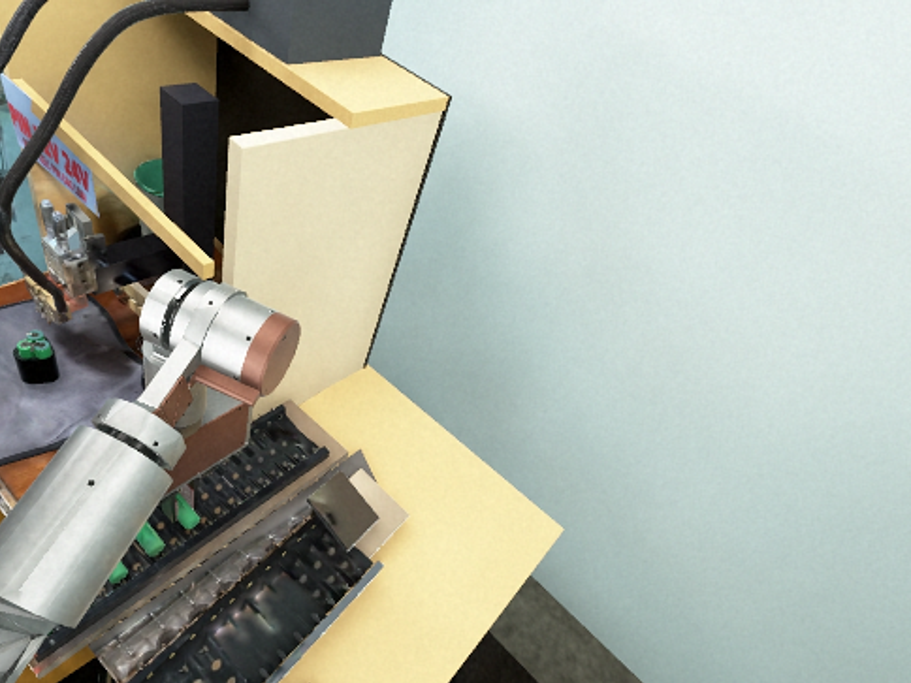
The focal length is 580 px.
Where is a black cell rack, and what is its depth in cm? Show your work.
Location: (202, 670)
Endpoints: (223, 591), (296, 663)
Apparent size = √((296 − 223)² + (663 − 591)²) = 103 px
Actual size ≈ 11.0 cm
Depth = focal length × actual size / apparent size = 580 × 11.0 / 103 = 61.9 cm
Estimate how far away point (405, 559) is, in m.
0.763
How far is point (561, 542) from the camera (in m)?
1.498
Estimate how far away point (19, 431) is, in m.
0.727
